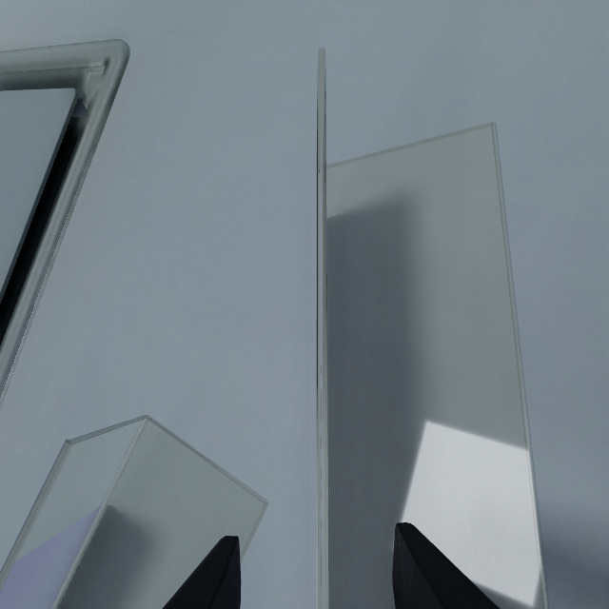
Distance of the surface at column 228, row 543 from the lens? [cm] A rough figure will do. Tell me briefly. That's 10 cm.
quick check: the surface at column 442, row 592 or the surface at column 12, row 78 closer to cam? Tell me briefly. I'd say the surface at column 442, row 592.
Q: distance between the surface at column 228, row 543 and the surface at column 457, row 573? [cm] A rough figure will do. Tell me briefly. About 4 cm apart.
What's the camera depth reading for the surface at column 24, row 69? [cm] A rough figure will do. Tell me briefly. Close to 27 cm.
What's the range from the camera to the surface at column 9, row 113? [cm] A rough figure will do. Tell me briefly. Roughly 27 cm from the viewpoint.
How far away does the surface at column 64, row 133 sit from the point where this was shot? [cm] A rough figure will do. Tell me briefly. I'd say 25 cm.
